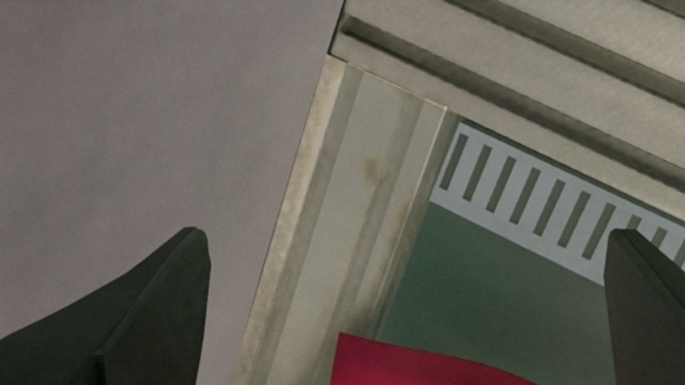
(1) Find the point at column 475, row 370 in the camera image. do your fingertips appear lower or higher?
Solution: The fingertips are higher in the camera image.
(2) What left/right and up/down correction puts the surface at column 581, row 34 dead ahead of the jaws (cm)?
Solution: Approximately 6.7 cm right and 3.6 cm up.
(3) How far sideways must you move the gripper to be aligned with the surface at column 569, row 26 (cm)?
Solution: Just about 6.2 cm right.
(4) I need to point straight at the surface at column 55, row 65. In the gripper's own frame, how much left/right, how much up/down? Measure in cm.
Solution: Move 9.4 cm left and 4.2 cm up.
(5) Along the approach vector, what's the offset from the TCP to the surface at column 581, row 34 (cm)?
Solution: 18.4 cm.
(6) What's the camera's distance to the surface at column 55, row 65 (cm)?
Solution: Looks like 24.8 cm.
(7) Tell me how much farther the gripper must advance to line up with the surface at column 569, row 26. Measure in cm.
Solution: About 18.6 cm, forward only.
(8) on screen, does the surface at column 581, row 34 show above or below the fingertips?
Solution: In the picture, the surface at column 581, row 34 is above the fingertips.
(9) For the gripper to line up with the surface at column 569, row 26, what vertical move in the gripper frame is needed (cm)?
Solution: You need 3.9 cm up.
